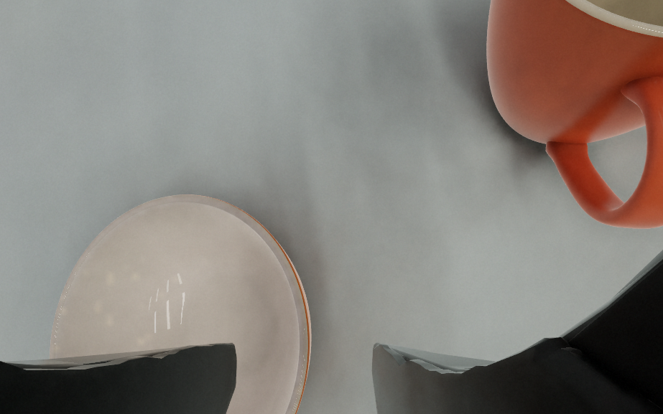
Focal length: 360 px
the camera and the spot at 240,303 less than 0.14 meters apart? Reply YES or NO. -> NO
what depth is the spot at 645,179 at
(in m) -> Somewhere near 0.087 meters.
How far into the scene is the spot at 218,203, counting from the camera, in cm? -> Somewhere near 15.1 centimeters.
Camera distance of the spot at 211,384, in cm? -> I'd estimate 8.5 centimeters.
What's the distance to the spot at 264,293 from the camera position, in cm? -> Close to 18.8 centimeters.
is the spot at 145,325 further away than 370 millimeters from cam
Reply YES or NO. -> NO
